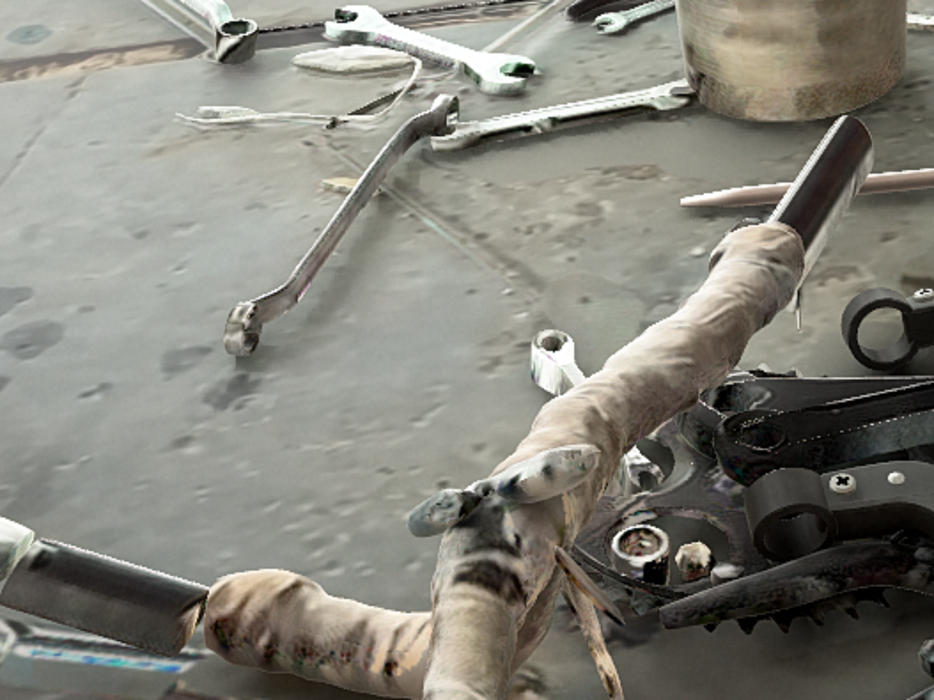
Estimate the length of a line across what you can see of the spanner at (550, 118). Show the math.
Physical size ≈ 13.2 cm
Opposite edges: (431, 141), (694, 92)
Size in the image = √((694 - 431)² + (141 - 92)²) = 268 px
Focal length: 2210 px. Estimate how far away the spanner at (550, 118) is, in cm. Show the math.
Distance = focal length × physical size / size in the image = 2210 × 13.2 / 268 = 108.9 cm
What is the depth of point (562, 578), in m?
0.716
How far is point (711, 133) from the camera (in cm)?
106.6
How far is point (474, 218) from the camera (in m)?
1.027
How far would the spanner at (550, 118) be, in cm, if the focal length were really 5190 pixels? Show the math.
Distance = focal length × physical size / size in the image = 5190 × 13.2 / 268 = 255.6 cm
